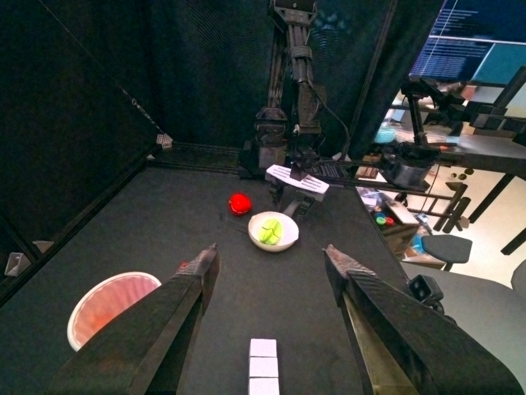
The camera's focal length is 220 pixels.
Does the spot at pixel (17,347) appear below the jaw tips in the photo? Yes.
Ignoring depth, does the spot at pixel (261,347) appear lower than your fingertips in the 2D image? Yes.
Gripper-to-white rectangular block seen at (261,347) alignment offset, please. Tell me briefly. Shift it 0.7 cm to the left and 24.3 cm down.
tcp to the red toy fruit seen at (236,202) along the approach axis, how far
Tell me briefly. About 37.6 cm along the axis.
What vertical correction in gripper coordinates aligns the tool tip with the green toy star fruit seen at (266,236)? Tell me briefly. The gripper should go 22.2 cm down.
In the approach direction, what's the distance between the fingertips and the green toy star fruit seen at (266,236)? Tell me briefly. Looks like 27.2 cm.
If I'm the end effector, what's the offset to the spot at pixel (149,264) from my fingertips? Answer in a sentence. 23.5 cm to the left, 24.5 cm down and 21.3 cm forward to get there.
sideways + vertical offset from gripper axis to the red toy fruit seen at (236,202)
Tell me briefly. Move 7.2 cm to the left and 19.9 cm down.
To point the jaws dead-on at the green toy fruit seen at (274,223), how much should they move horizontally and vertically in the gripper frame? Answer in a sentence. Move the gripper 2.3 cm to the right and 21.6 cm down.
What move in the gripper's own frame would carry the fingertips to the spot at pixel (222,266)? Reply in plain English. Estimate: 9.0 cm to the left, 25.8 cm down and 22.0 cm forward.
